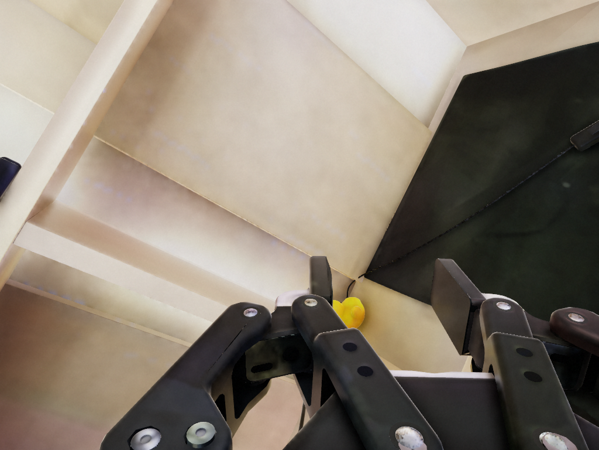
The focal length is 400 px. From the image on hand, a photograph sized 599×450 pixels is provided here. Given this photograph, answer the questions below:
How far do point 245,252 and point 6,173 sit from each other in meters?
0.40

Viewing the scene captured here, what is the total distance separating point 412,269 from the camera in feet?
1.97

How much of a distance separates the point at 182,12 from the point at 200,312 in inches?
15.39

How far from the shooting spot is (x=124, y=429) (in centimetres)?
7.7

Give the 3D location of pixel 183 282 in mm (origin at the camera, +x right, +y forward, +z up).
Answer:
(-98, 338, -48)

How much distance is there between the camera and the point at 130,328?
0.51 m

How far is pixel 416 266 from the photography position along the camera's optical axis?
23.45 inches

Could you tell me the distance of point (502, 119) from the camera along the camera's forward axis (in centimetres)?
59.5

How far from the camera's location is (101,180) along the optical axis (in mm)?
525

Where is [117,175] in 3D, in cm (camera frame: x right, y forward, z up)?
(-24.3, 53.3, 6.6)

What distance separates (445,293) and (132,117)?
0.45 metres

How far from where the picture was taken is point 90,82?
0.870 feet

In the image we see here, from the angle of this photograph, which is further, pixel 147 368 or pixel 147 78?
pixel 147 368

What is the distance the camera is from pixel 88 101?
0.872 feet

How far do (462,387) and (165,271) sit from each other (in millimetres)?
295

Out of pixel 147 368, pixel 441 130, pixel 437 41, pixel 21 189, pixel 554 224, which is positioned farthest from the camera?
pixel 437 41

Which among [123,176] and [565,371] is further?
[123,176]
